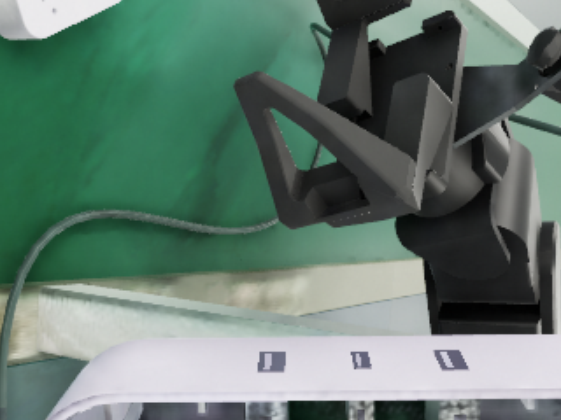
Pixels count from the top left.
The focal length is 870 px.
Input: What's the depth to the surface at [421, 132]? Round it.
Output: ~0.38 m.
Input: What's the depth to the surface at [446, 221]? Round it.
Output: ~0.45 m.
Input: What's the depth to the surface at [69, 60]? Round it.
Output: ~0.55 m.
